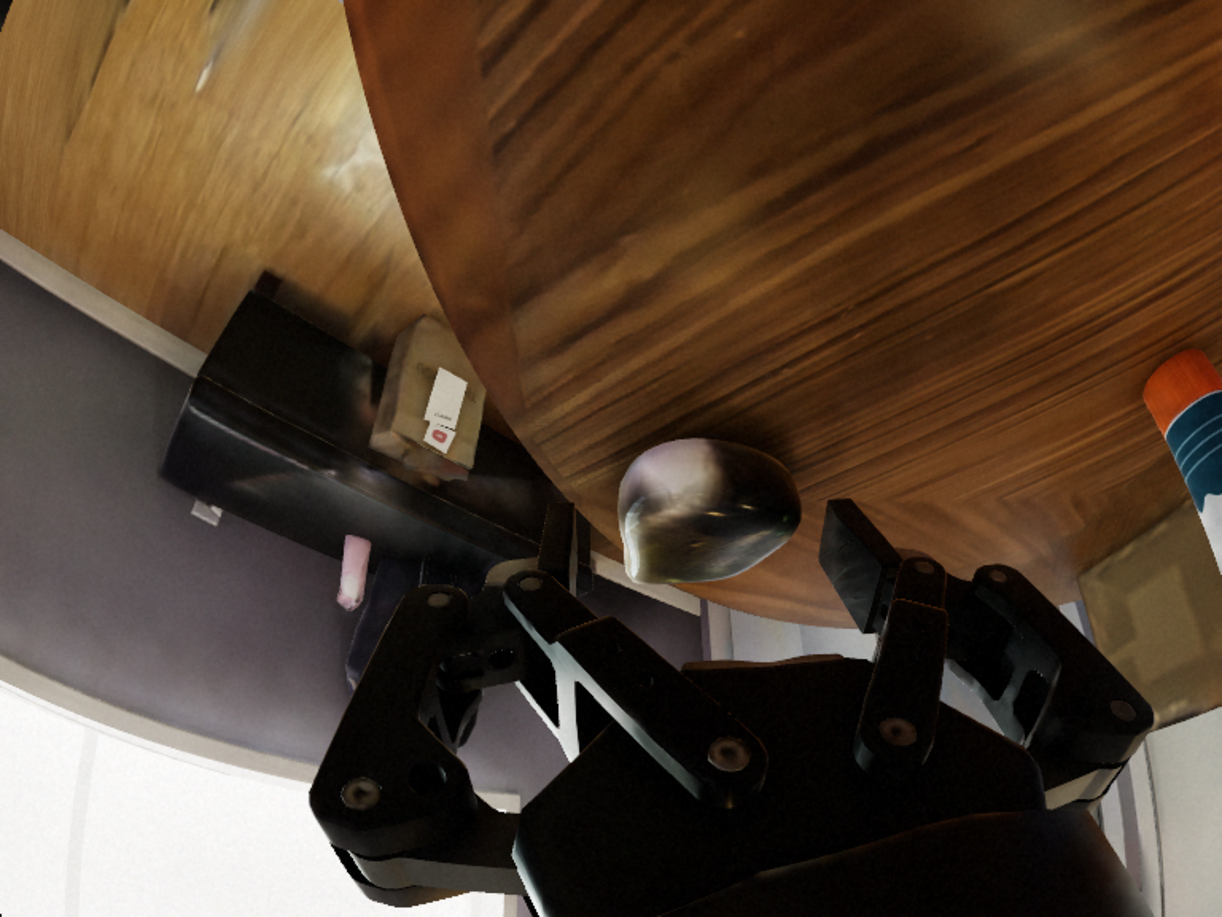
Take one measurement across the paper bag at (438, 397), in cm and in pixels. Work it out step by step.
Real size ≈ 25.3 cm
Endpoints: (383, 384), (483, 409)
Apparent size = √((483 − 383)² + (409 − 384)²) = 103 px
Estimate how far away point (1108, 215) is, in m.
0.083
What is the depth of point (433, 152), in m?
0.084
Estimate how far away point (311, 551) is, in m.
1.490
